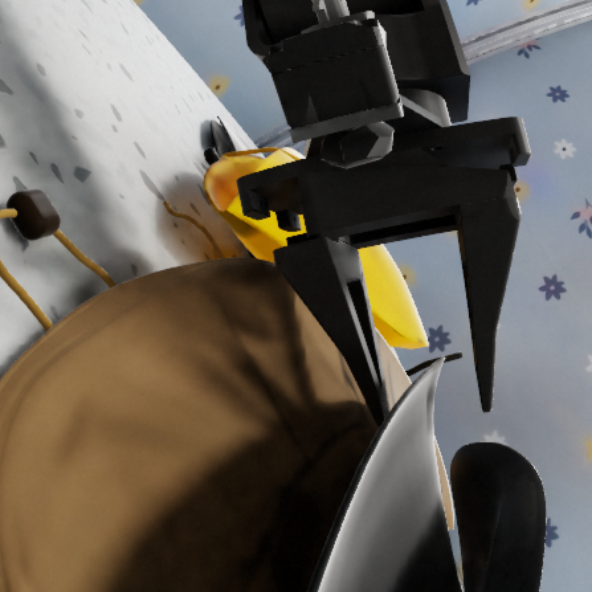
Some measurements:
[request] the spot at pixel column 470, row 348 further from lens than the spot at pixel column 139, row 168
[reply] Yes
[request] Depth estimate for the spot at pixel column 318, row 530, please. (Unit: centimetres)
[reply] It's about 18.0cm away.
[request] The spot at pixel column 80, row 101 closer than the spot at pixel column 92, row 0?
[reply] Yes
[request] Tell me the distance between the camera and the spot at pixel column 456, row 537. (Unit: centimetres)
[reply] 62.5cm from the camera.
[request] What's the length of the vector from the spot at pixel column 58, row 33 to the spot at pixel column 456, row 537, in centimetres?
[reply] I get 66.8cm.
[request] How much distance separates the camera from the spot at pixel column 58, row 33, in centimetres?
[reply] About 29.9cm.
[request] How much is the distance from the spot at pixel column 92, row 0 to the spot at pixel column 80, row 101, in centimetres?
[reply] About 20.8cm, straight-line.
